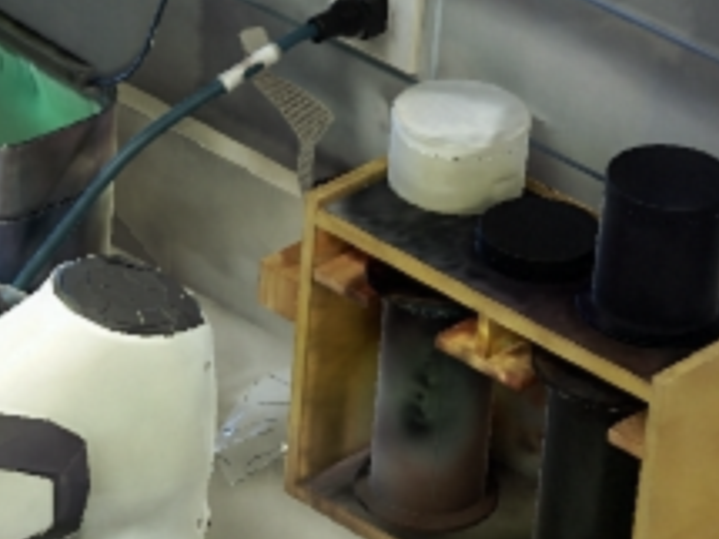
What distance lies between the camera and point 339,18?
2.512m

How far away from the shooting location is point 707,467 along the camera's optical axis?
236.0 cm

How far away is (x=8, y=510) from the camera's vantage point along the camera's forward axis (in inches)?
77.99

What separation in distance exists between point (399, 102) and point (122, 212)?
34.2cm

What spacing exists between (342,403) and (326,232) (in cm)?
12.7

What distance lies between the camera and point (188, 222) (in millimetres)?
2704

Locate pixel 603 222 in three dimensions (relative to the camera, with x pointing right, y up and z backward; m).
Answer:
(0.129, 0.025, -2.333)

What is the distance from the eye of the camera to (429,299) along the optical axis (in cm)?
242.7

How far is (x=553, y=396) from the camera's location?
2.386 m

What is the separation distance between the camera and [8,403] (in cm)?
197.7

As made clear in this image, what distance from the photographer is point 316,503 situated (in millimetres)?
2523

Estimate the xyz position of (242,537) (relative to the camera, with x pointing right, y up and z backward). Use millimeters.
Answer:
(-66, -152, -2498)
